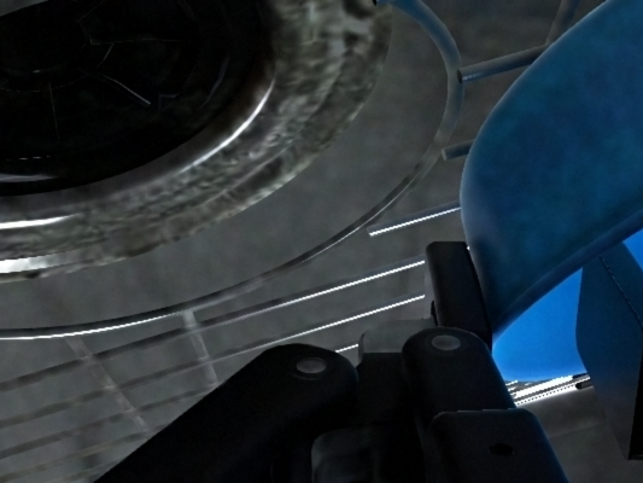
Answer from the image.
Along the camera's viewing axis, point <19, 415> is 23.6 centimeters out.
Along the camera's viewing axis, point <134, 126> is 20.1 centimeters out.
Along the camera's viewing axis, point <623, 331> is 13.8 centimeters out.
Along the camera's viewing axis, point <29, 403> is 29.9 centimeters out.
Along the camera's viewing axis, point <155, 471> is 9.7 centimeters out.
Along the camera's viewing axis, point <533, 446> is 9.3 centimeters out.
